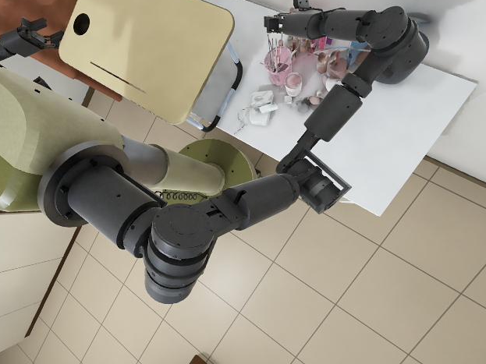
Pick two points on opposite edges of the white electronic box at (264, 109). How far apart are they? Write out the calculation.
Actual size ~ 11.8 cm
Opposite edges: (264, 91), (264, 125)
Size in pixels = 125 - 91 = 34 px
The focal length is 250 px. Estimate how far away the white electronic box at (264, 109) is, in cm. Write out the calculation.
Distance = focal length * actual size / size in pixels = 250 * 11.8 / 34 = 86.8 cm
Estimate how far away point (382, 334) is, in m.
1.456
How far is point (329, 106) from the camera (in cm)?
46.5
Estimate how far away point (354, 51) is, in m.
0.725
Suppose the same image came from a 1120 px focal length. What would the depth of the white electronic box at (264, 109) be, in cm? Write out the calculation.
Distance = focal length * actual size / size in pixels = 1120 * 11.8 / 34 = 388.7 cm
